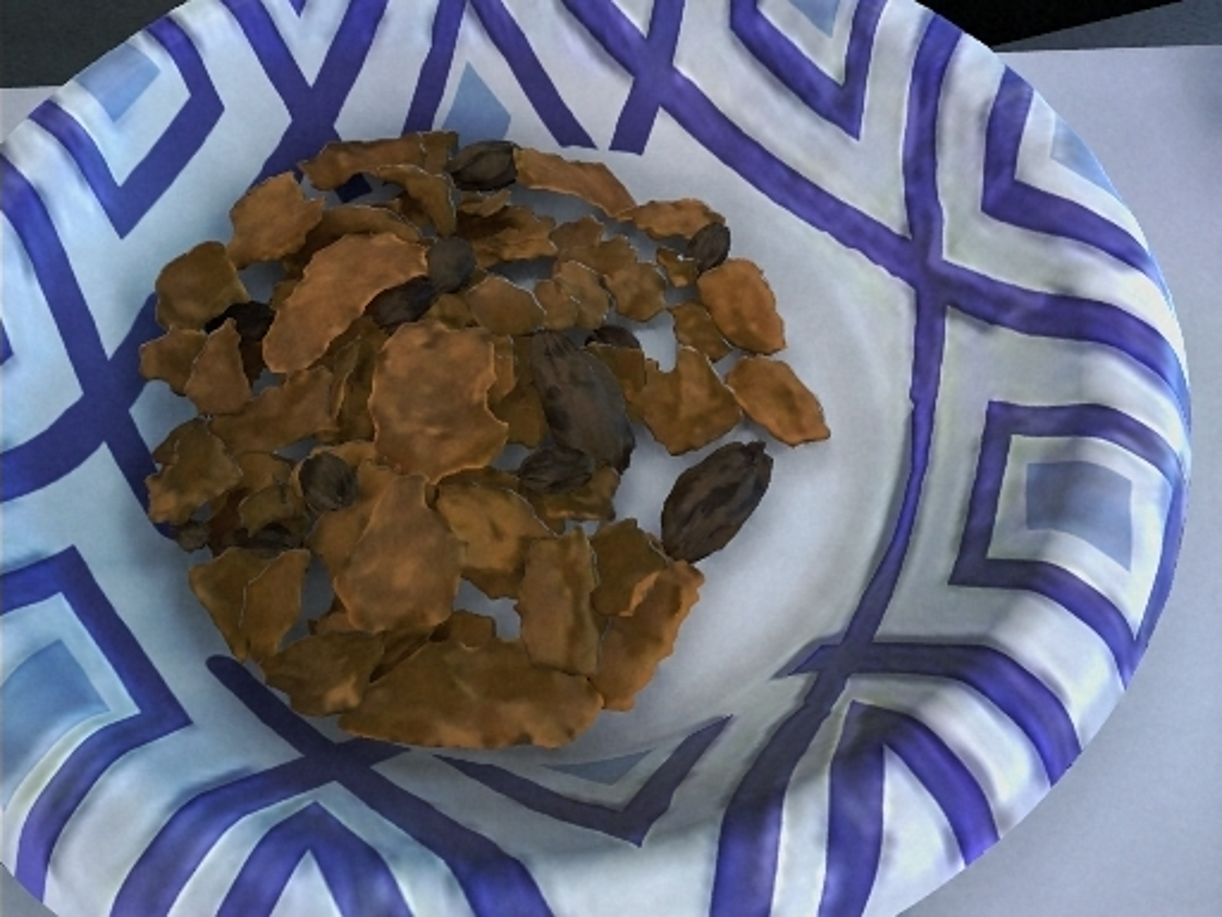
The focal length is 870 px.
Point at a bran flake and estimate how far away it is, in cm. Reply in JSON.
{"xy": [504, 681], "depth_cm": 10.4}
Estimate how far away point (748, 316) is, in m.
0.137
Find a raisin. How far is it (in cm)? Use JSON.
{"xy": [576, 407], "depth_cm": 11.9}
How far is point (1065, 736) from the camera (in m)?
0.077
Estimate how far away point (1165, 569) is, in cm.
8.5
